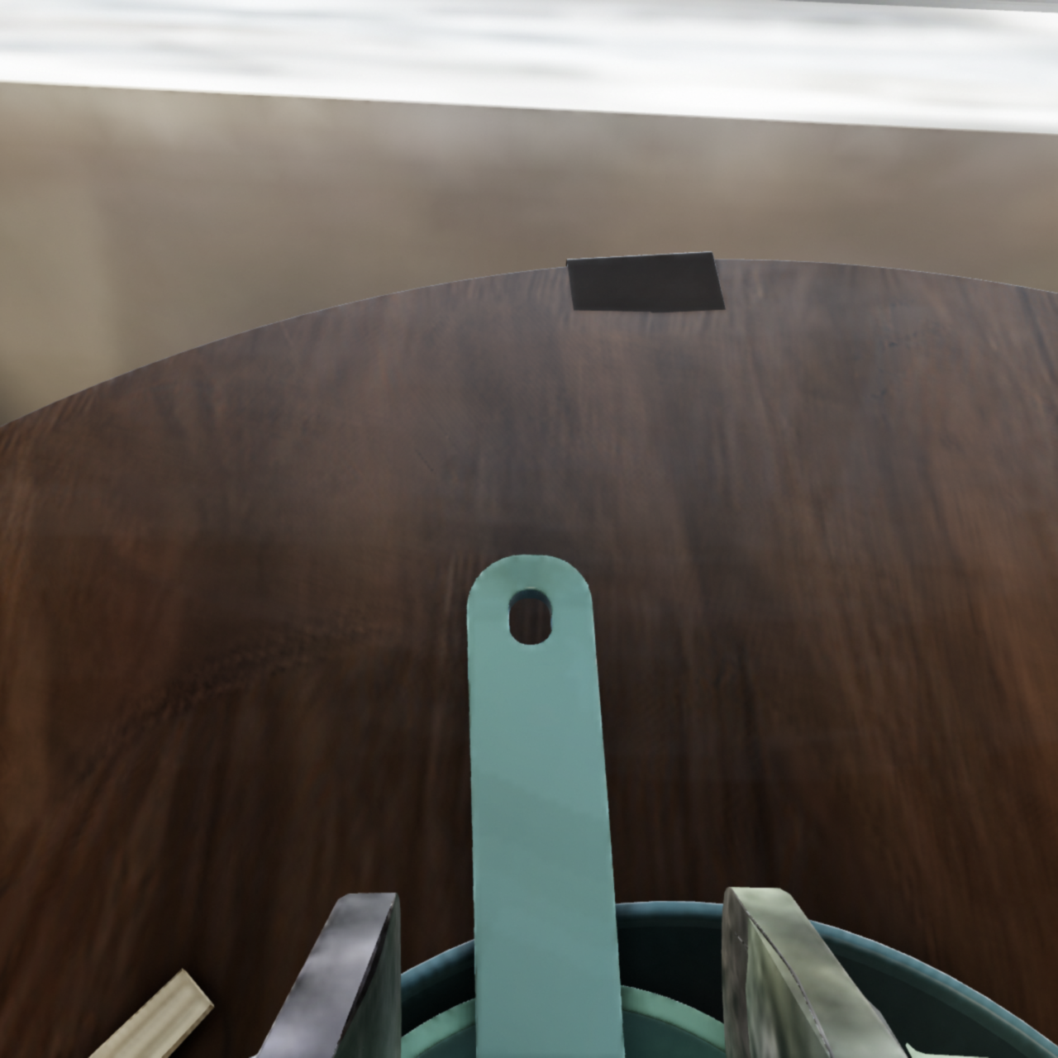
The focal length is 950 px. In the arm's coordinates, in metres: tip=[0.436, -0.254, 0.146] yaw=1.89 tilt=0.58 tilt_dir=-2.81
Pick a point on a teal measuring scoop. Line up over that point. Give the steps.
Teal measuring scoop: at (555, 836)
Where the gripper would land: (557, 1017)
Gap right in the picture ≈ 0.000 m
Gap up in the picture ≈ 0.025 m
Picture right, in the arm's axes = (cos(yaw), sin(yaw)) = (cos(1.89), sin(1.89)) = (-0.314, 0.949)
Picture up, in the arm's axes = (-sin(yaw), cos(yaw)) = (-0.949, -0.314)
Move = gap right * picture right + gap up * picture up = 0.000 * (-0.314, 0.949) + 0.025 * (-0.949, -0.314) = (-0.024, -0.008) m
New position = tip + move = (0.436, -0.254) + (-0.024, -0.008) = (0.412, -0.262) m
Length of the move = sqrt((-0.024)^2 + (-0.008)^2) = 0.025 m
Lined up to begin with (within 0.02 m)? 0.025 >= 0.02, so no
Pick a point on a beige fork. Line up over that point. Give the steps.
Beige fork: at (184, 996)
Where the gripper would land: (557, 1017)
Gap right in the picture ≈ -0.077 m
Gap up in the picture ≈ 0.009 m
Picture right, in the arm's axes = (cos(yaw), sin(yaw)) = (cos(1.89), sin(1.89)) = (-0.314, 0.949)
Picture up, in the arm's axes = (-sin(yaw), cos(yaw)) = (-0.949, -0.314)
Move = gap right * picture right + gap up * picture up = -0.077 * (-0.314, 0.949) + 0.009 * (-0.949, -0.314) = (0.016, -0.076) m
New position = tip + move = (0.436, -0.254) + (0.016, -0.076) = (0.452, -0.330) m
Length of the move = sqrt(0.016^2 + (-0.076)^2) = 0.078 m
Lined up to begin with (within 0.02 m)? 0.078 >= 0.02, so no
